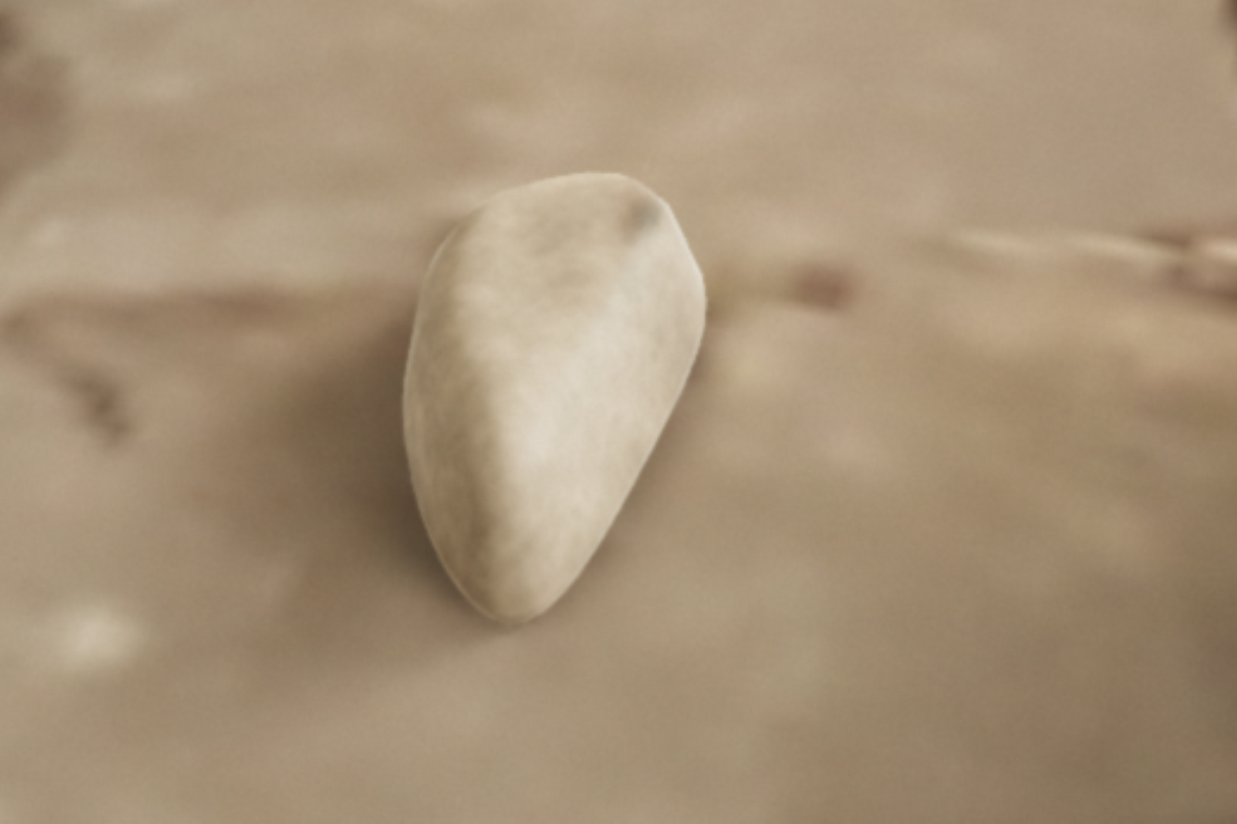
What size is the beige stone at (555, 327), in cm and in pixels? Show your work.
Actual size ≈ 4.4 cm
Edges: (439, 560), (630, 178)
Size in the image = sqrt((630 - 439)^2 + (560 - 178)^2) = 427 px
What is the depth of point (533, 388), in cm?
25.3
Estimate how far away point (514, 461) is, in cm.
24.8
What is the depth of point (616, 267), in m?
0.265
